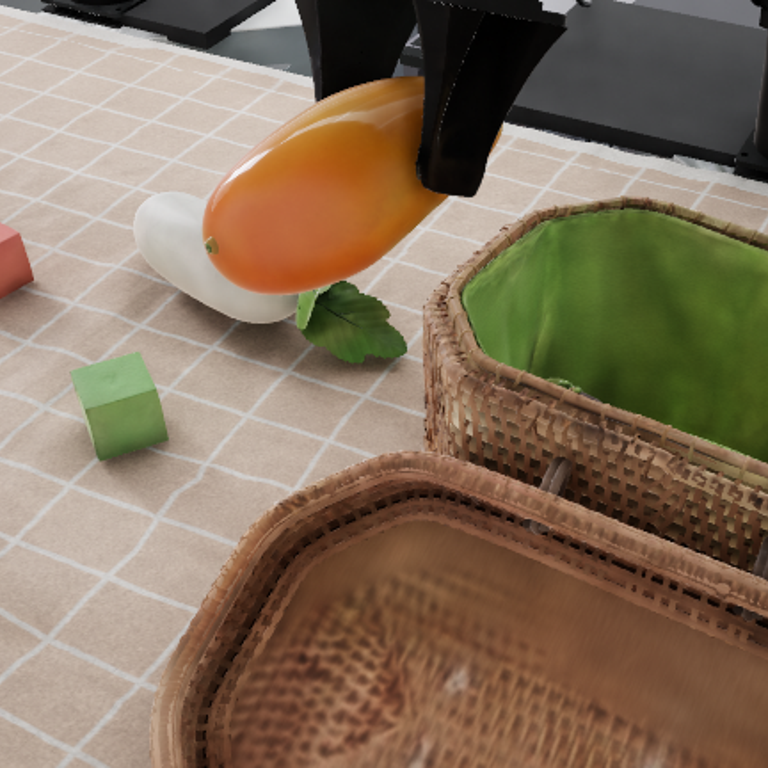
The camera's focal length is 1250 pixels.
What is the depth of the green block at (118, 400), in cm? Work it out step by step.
Actual size ≈ 4.7 cm
Opposite edges: (106, 361), (134, 451)
Size in pixels = √((134 − 106)² + (451 − 361)²) = 94 px
Depth = focal length × actual size ÷ size in pixels = 1250 × 4.7 ÷ 94 = 62.5 cm
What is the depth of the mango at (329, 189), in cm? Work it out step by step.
Actual size ≈ 5.9 cm
Opposite edges: (285, 122), (377, 261)
Size in pixels = √((377 − 285)² + (261 − 122)²) = 167 px
Depth = focal length × actual size ÷ size in pixels = 1250 × 5.9 ÷ 167 = 44.2 cm
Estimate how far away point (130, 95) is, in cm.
90.6
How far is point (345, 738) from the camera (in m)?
0.448
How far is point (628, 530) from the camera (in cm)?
43.2
